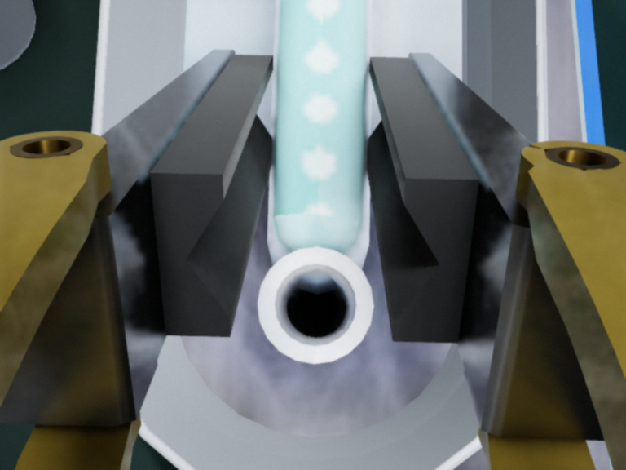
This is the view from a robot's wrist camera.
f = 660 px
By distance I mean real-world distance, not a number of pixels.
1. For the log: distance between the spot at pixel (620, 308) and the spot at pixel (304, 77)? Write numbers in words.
three inches
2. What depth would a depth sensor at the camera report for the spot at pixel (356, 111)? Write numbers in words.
four inches
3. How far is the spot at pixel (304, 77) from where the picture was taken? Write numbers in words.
four inches
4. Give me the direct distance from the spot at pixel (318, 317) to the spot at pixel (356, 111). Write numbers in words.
two inches
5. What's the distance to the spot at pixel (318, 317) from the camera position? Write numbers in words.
six inches
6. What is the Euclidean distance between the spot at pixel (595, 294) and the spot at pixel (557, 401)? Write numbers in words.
one inch
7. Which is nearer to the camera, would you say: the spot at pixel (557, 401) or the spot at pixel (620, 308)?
the spot at pixel (620, 308)
